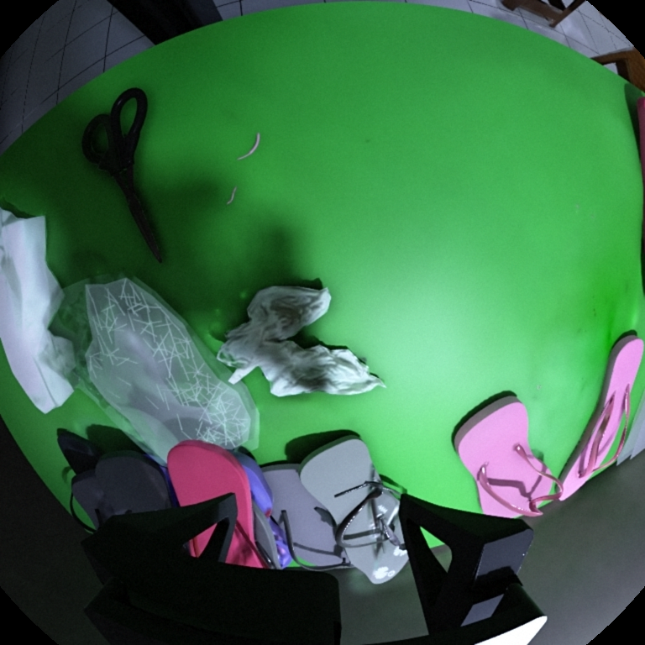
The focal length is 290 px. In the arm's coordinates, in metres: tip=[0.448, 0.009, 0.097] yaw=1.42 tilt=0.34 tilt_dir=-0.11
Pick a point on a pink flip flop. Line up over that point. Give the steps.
Pink flip flop: at (615, 387)
Going straight down, the gripper lands at: (317, 413)
Error right in the image ≈ 0.335 m
Error up in the image ≈ -0.007 m, ignoring height (the point only appears above the landing spot because of the viewpoint)
Image right, in the arm's axes = (cos(yaw), sin(yaw)) = (cos(1.42), sin(1.42)) = (0.150, 0.989)
Image up, in the arm's axes = (-sin(yaw), cos(yaw)) = (-0.989, 0.150)
Move = error right * image right + error up * image up = 0.335 * (0.150, 0.989) + (-0.007) * (-0.989, 0.150) = (0.057, 0.330) m
Target = tip + move = (0.448, 0.009) + (0.057, 0.330) = (0.505, 0.339) m
Length of the move = sqrt(0.057^2 + 0.330^2) = 0.335 m
Lined up before moving (within 0.02 m)? 0.335 >= 0.02, so no
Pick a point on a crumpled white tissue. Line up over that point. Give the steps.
Crumpled white tissue: at (333, 372)
Going straight down, the gripper lands at: (317, 413)
Error right in the image ≈ 0.011 m
Error up in the image ≈ 0.041 m
Image right, in the arm's axes = (cos(yaw), sin(yaw)) = (cos(1.42), sin(1.42)) = (0.150, 0.989)
Image up, in the arm's axes = (-sin(yaw), cos(yaw)) = (-0.989, 0.150)
Move = error right * image right + error up * image up = 0.011 * (0.150, 0.989) + 0.041 * (-0.989, 0.150) = (-0.039, 0.017) m
Target = tip + move = (0.448, 0.009) + (-0.039, 0.017) = (0.409, 0.026) m
Length of the move = sqrt((-0.039)^2 + 0.017^2) = 0.043 m
Lined up before moving (within 0.02 m)? 0.043 >= 0.02, so no
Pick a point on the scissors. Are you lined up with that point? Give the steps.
Scissors: at (117, 147)
Going straight down, the gripper lands at: (317, 413)
Error right in the image ≈ -0.133 m
Error up in the image ≈ 0.197 m
Image right, in the arm's axes = (cos(yaw), sin(yaw)) = (cos(1.42), sin(1.42)) = (0.150, 0.989)
Image up, in the arm's axes = (-sin(yaw), cos(yaw)) = (-0.989, 0.150)
Move = error right * image right + error up * image up = -0.133 * (0.150, 0.989) + 0.197 * (-0.989, 0.150) = (-0.215, -0.102) m
Target = tip + move = (0.448, 0.009) + (-0.215, -0.102) = (0.233, -0.093) m
Length of the move = sqrt((-0.215)^2 + (-0.102)^2) = 0.238 m
Lined up (within 0.02 m)? 0.238 >= 0.02, so no
